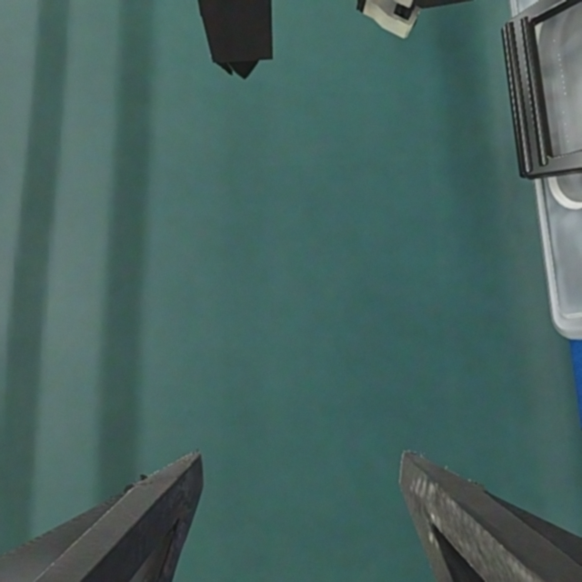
Operator: Please give the three-axis offset from the jaws to the spot at pixel [276, 515]. Answer in cm. Positive means right and up and forward.
Robot: (-2.0, -28.5, +25.4)
Operator: Please report the distance between the lens and the spot at pixel [373, 299]. Answer in cm.
Robot: 50.7
Operator: Please report the left/right offset of the spot at pixel [228, 235] from the gripper. Answer in cm. Use signs: + is right.
Robot: -8.3
Operator: Along the approach axis only, how far from the fingertips to the spot at pixel [228, 235]? Answer in cm.
Robot: 40.0
Operator: The spot at pixel [373, 299] right of the gripper? Reply YES or NO.
Robot: YES
